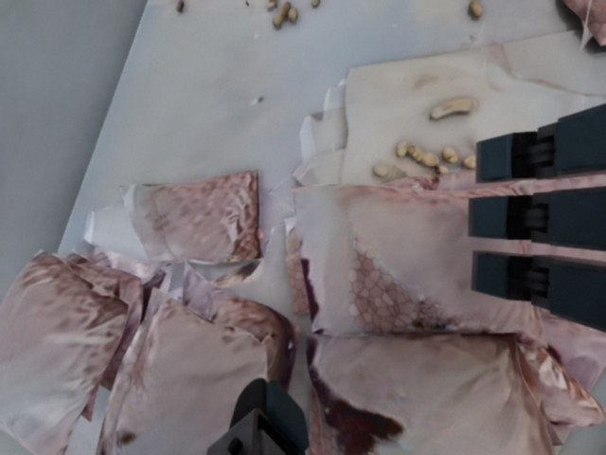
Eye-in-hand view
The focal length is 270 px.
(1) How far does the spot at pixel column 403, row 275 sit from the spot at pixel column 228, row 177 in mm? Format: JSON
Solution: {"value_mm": 280}
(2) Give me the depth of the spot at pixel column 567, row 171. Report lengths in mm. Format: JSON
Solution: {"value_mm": 122}
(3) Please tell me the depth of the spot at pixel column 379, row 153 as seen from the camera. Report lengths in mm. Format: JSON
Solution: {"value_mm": 353}
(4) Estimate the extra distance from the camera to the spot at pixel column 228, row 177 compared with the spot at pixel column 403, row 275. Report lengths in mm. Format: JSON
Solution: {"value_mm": 155}
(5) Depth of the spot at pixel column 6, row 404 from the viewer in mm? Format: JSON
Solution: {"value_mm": 333}
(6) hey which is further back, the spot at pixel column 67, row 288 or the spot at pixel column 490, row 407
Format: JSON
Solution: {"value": "spot at pixel column 67, row 288"}
